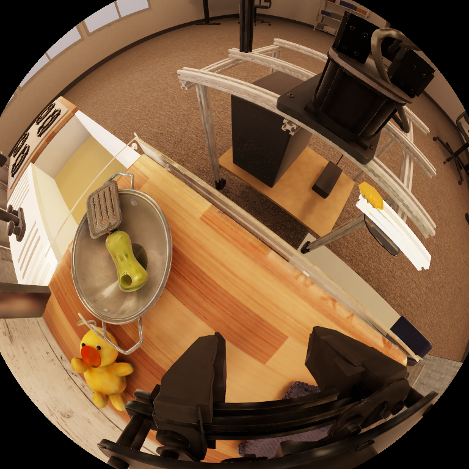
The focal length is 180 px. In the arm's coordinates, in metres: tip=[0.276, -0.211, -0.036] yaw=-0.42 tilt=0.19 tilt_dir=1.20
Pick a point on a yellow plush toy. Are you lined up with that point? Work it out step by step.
Yellow plush toy: at (102, 376)
Where the gripper would land: (257, 328)
Error right in the picture ≈ -0.124 m
Error up in the picture ≈ -0.052 m
Picture right, in the arm's axes = (cos(yaw), sin(yaw)) = (cos(-0.42), sin(-0.42)) = (0.913, -0.408)
Picture up, in the arm's axes = (-sin(yaw), cos(yaw)) = (0.408, 0.913)
Move = error right * picture right + error up * picture up = -0.124 * (0.913, -0.408) + (-0.052) * (0.408, 0.913) = (-0.134, 0.003) m
Target = tip + move = (0.276, -0.211) + (-0.134, 0.003) = (0.142, -0.208) m
Length of the move = sqrt((-0.134)^2 + 0.003^2) = 0.134 m
Lined up (within 0.02 m)? 0.134 >= 0.02, so no
